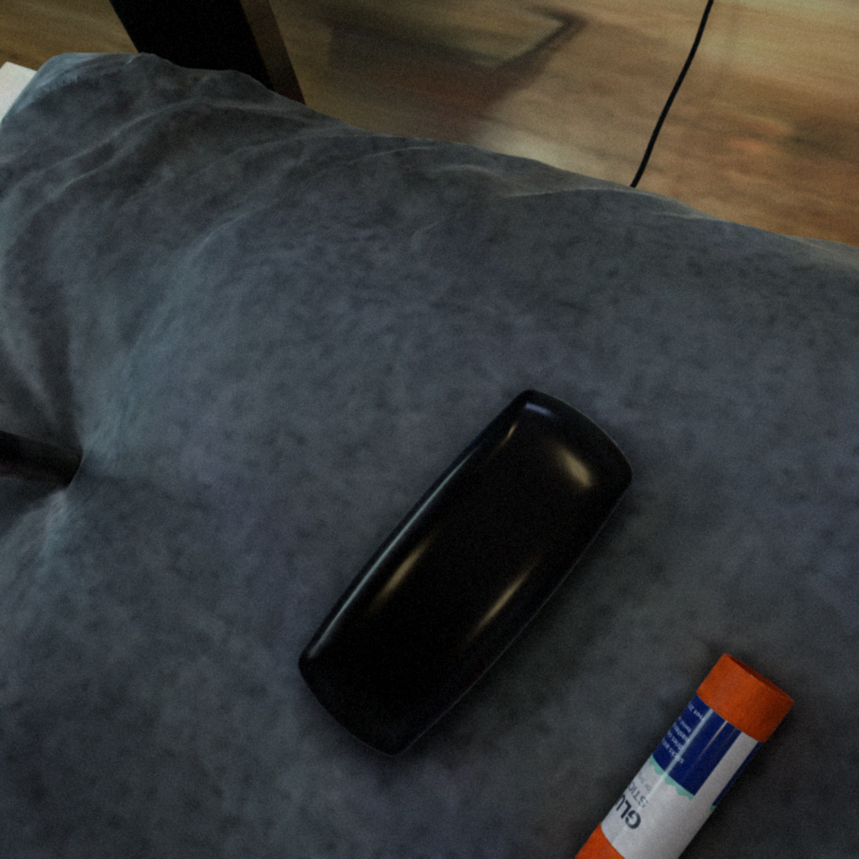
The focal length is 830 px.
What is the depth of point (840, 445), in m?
0.346
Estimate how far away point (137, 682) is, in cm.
36.6
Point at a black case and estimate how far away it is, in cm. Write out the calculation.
Position in the image: (484, 584)
Edge pixels: (336, 722), (593, 420)
Size in the image = sqrt((593 - 336)**2 + (722 - 420)**2) = 397 px
Real size ~ 15.7 cm
Depth = focal length * real size / size in the image = 830 * 15.7 / 397 = 32.8 cm
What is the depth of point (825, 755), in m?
0.298
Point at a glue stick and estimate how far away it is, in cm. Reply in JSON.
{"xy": [663, 799], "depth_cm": 28.9}
